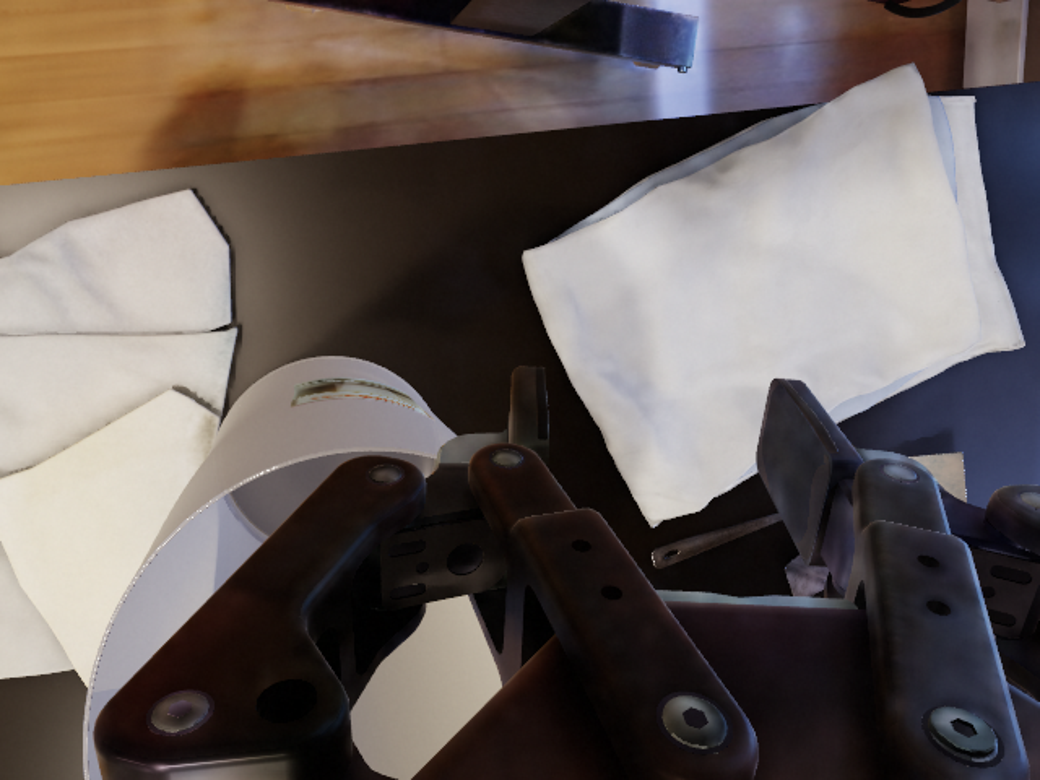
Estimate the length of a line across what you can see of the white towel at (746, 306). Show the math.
Real size ≈ 38.3 cm
Opposite edges: (576, 392), (984, 186)
Size in pixels = √((984 − 576)² + (392 − 186)²) = 457 px
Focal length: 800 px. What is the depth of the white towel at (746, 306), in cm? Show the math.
Distance = focal length × real size / size in pixels = 800 × 38.3 / 457 = 67.0 cm
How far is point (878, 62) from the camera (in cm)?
143.5
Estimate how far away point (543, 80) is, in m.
1.301
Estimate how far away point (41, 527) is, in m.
0.529
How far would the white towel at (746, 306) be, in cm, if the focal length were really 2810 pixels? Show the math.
Distance = focal length × real size / size in pixels = 2810 × 38.3 / 457 = 235.5 cm
